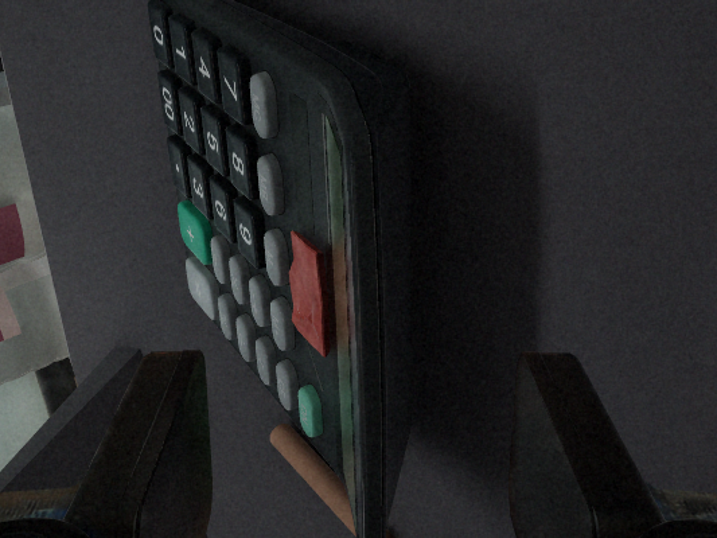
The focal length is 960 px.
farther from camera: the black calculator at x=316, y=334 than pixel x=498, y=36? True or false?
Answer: true
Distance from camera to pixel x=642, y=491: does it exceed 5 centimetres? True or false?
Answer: true
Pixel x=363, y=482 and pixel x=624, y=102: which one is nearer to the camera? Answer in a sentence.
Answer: Pixel x=624, y=102 is closer.
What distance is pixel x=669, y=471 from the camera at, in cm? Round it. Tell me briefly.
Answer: Approximately 21 centimetres.
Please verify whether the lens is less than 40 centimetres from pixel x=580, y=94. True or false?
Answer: true
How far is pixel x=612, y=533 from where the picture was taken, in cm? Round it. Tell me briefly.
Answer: Approximately 8 centimetres.
